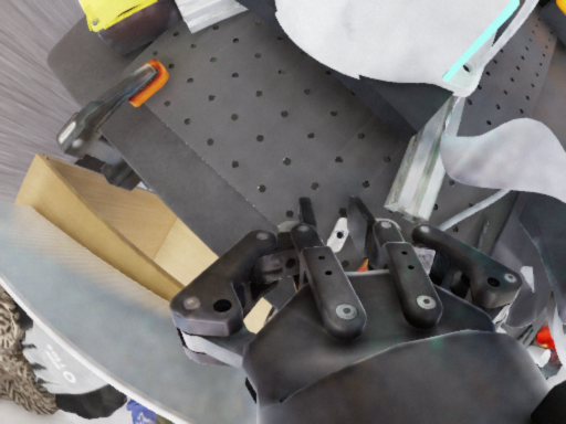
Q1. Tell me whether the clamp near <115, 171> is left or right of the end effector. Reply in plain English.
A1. The clamp near <115, 171>? left.

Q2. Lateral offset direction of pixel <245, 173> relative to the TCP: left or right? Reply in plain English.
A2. Left, judging by the image.

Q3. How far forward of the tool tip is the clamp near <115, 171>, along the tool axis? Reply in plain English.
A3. 87 mm in the pointing direction.

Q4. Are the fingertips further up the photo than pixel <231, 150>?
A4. No.

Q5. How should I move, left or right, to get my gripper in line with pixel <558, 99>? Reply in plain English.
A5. I'm going with right.

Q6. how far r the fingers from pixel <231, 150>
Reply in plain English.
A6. I estimate 79 mm.

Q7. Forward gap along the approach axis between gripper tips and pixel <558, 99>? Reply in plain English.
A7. That'd be 84 mm.

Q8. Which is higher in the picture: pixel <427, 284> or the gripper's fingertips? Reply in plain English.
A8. In the picture, the gripper's fingertips appear higher than pixel <427, 284>.

